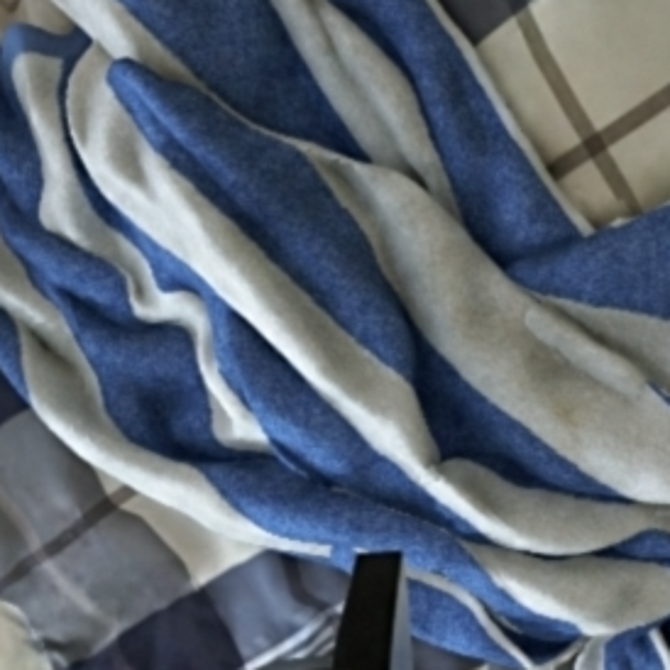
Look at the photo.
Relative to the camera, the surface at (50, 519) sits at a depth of 70.4 cm.
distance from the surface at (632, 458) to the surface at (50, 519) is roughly 38.5 cm
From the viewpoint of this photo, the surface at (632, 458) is 52.0 cm away.
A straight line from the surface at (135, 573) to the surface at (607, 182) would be 38.0 cm long.
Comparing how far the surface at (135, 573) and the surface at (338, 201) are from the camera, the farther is the surface at (135, 573).
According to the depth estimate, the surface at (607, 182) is 56.5 cm from the camera.
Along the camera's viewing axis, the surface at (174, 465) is 60.4 cm out.
